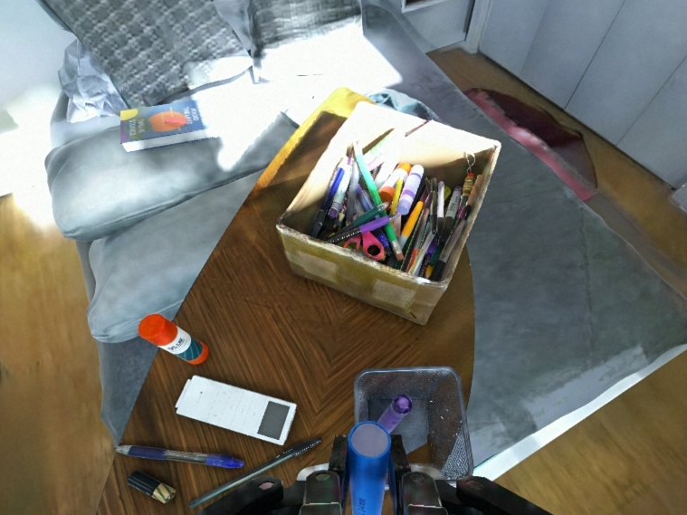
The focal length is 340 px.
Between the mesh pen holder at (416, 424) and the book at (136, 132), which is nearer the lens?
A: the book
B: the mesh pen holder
B
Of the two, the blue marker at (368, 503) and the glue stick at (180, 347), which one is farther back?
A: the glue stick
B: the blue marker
A
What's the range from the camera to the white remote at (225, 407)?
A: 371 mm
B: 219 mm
A
